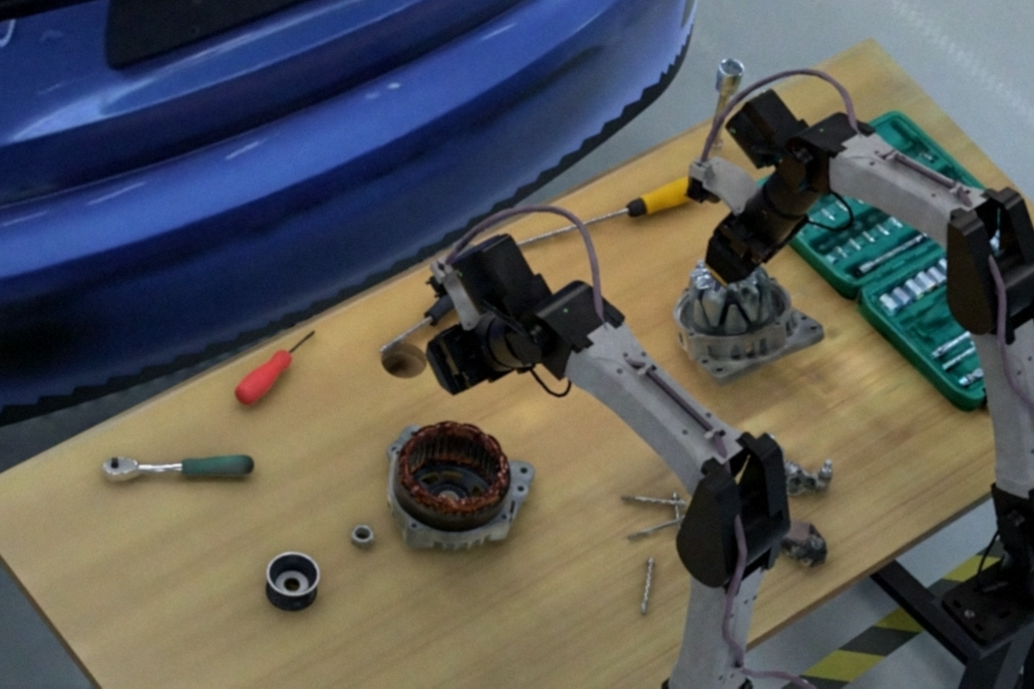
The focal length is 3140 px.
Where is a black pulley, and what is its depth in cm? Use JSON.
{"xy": [305, 575], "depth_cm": 329.0}
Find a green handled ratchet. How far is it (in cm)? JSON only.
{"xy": [210, 466], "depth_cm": 336.7}
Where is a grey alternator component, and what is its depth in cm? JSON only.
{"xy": [731, 323], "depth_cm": 352.4}
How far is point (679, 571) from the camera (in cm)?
336.5
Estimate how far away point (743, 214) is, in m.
3.460
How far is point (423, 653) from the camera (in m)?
3.252
